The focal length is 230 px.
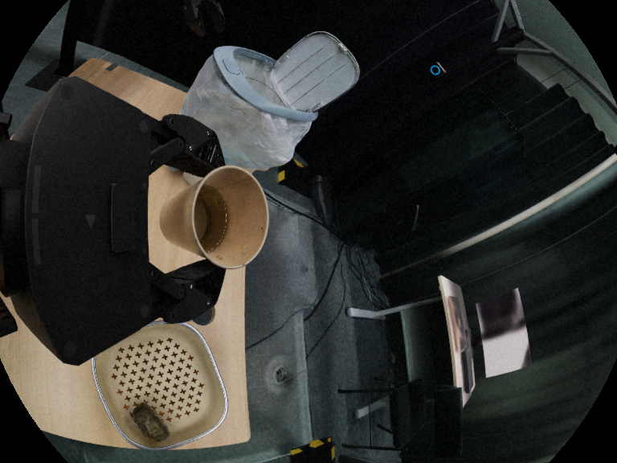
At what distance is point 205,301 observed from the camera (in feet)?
0.45

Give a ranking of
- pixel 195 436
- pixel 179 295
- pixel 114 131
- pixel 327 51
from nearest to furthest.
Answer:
1. pixel 114 131
2. pixel 179 295
3. pixel 195 436
4. pixel 327 51

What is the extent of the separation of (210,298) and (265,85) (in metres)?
0.46

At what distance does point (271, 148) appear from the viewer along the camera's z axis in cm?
34.2

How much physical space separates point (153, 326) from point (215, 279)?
0.13 m

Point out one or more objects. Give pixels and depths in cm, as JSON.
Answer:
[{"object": "tea bag", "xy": [157, 433], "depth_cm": 12.4}, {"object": "brown paper cup", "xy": [205, 208], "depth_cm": 18.5}, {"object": "bin", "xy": [238, 105], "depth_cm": 27.6}, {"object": "whitish container", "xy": [265, 131], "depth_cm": 32.0}]

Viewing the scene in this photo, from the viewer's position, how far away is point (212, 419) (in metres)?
0.19

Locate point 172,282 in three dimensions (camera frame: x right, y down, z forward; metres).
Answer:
(-0.070, 0.026, 0.102)

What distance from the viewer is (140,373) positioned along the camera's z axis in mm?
173

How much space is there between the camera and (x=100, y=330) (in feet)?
0.14

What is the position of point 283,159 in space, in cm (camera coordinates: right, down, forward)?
(-4.1, -11.8, 36.3)

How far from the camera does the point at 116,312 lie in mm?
52

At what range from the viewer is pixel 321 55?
1.123 feet

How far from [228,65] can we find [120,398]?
0.45 metres

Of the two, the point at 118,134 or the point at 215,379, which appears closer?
the point at 118,134

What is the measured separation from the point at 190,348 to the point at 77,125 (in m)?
0.27

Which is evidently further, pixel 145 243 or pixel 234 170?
pixel 234 170

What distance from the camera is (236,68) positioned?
270 mm
